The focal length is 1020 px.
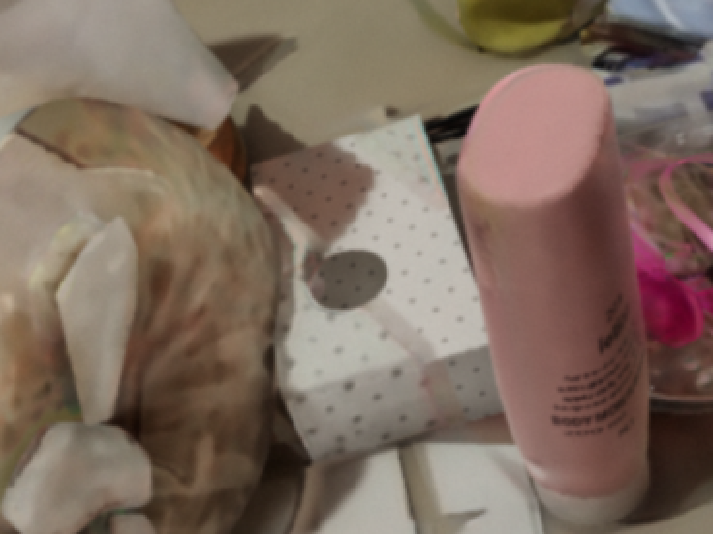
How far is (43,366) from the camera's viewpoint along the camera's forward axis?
286 millimetres

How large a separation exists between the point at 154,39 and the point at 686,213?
0.247 meters

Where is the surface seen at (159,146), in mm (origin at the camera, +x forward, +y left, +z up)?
(372, 72, 44)

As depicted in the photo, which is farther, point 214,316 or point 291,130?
point 291,130

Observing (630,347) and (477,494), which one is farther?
(477,494)

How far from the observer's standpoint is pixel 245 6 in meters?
0.629

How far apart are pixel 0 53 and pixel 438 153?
0.219 m

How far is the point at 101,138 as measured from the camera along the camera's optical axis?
354 mm

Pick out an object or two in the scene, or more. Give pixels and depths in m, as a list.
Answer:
- pink lotion bottle (535,124): 0.248 m
- white dotted box (415,356): 0.361 m

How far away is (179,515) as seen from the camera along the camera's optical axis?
326 millimetres

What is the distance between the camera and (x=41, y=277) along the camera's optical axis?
11.44 inches

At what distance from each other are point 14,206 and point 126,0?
123mm

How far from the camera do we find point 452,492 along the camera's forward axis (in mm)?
368

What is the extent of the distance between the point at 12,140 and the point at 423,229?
6.18 inches

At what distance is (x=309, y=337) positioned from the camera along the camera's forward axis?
37.9 cm

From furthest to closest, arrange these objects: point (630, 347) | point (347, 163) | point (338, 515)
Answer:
1. point (347, 163)
2. point (338, 515)
3. point (630, 347)

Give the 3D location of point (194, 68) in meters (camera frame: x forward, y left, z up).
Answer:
(0.503, 0.080, 0.097)

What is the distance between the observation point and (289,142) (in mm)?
530
